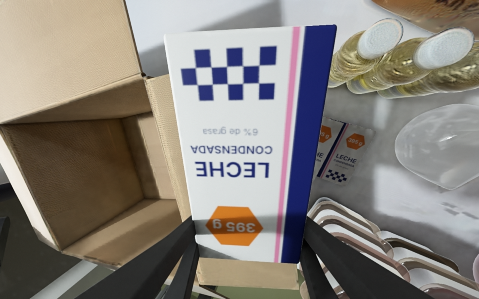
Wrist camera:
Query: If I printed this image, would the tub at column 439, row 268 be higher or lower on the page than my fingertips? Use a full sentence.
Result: The tub at column 439, row 268 is lower in the image.
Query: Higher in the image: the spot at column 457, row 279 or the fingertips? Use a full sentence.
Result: In the image, the fingertips appear higher than the spot at column 457, row 279.
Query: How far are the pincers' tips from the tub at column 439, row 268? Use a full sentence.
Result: The gap between the jaw tips and the tub at column 439, row 268 is about 38.6 centimeters.
